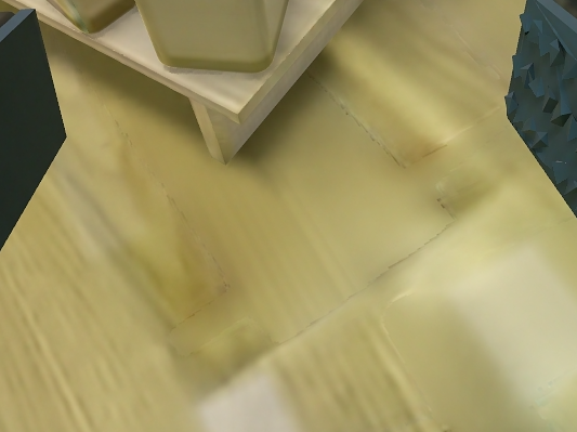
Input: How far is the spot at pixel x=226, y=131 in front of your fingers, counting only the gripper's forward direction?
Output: 14.1 centimetres
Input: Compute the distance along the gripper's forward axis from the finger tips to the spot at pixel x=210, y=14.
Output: 11.4 centimetres
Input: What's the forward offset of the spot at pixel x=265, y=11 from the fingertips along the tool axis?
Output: 11.8 centimetres
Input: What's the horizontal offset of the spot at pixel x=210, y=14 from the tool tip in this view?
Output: left 2.0 centimetres
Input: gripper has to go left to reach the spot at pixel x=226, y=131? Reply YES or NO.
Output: YES
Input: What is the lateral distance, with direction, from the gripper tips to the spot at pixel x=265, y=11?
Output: left 0.3 centimetres
